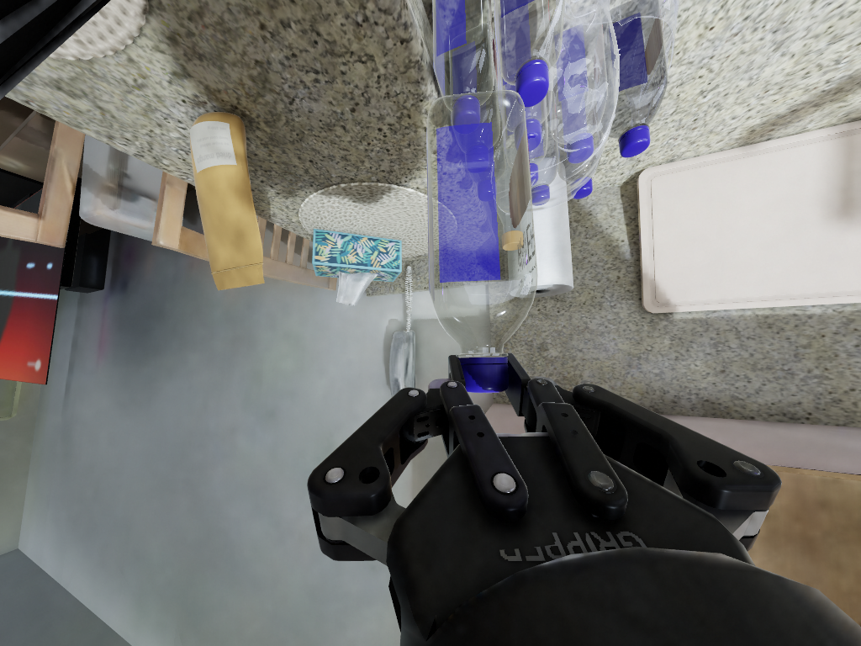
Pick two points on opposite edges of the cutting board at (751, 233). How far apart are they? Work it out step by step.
True size ≈ 34.9 cm
Opposite edges: (747, 145), (756, 307)
Size in pixels = √((756 − 747)² + (307 − 145)²) = 162 px
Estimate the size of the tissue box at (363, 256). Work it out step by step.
True size ≈ 22.7 cm
Opposite edges: (312, 252), (401, 259)
Size in pixels = √((401 − 312)² + (259 − 252)²) = 89 px
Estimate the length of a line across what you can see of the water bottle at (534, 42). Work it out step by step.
True size ≈ 6.2 cm
Opposite edges: (496, 42), (561, 42)
Size in pixels = 561 − 496 = 65 px
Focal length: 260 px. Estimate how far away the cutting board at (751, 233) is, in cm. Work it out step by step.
Distance = focal length × true size / size in pixels = 260 × 34.9 / 162 = 56.0 cm
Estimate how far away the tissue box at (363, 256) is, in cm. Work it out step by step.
Distance = focal length × true size / size in pixels = 260 × 22.7 / 89 = 66.3 cm
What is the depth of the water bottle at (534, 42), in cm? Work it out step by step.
Distance = focal length × true size / size in pixels = 260 × 6.2 / 65 = 24.8 cm
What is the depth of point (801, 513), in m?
0.319
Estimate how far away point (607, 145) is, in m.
0.550
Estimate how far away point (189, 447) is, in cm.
133.3
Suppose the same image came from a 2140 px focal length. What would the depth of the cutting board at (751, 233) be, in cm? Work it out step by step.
Distance = focal length × true size / size in pixels = 2140 × 34.9 / 162 = 461.0 cm
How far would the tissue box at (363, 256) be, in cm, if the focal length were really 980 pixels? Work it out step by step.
Distance = focal length × true size / size in pixels = 980 × 22.7 / 89 = 250.0 cm
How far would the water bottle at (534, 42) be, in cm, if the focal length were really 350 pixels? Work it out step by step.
Distance = focal length × true size / size in pixels = 350 × 6.2 / 65 = 33.4 cm
